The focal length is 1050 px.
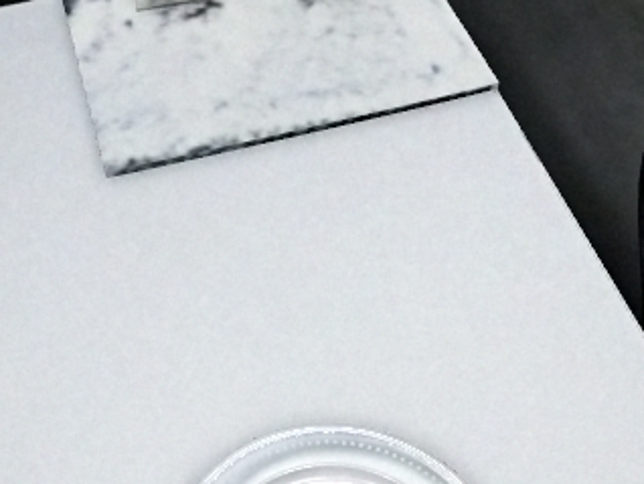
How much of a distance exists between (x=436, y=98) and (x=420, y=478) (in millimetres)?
297

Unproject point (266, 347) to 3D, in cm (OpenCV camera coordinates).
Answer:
(-3.5, 6.5, 66.0)

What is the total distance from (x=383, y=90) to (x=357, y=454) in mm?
290

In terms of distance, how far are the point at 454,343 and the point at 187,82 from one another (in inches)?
11.04

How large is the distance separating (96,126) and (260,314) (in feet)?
0.643

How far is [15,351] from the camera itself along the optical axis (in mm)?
648

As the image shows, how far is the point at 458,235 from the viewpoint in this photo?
0.718m

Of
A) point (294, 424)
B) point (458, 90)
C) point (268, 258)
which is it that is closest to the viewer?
point (294, 424)

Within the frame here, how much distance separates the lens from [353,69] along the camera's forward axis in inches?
31.33

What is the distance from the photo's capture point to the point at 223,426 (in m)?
0.628

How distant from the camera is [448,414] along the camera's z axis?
25.25 inches

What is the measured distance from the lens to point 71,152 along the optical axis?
745 millimetres

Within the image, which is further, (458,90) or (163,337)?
(458,90)

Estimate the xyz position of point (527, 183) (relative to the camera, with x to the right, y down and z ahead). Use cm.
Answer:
(14.1, -4.1, 74.8)

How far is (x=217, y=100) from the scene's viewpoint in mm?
772

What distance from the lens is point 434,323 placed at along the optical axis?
678 mm

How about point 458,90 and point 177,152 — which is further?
point 458,90

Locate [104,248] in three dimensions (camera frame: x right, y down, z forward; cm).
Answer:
(-14.6, 0.4, 69.8)

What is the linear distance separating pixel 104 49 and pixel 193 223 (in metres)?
0.181

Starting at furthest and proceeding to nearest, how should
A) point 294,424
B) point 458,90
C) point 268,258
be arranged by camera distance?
point 458,90 > point 268,258 > point 294,424

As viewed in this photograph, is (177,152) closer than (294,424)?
No

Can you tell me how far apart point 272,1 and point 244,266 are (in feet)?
0.836

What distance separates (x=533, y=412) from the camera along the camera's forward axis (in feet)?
2.118
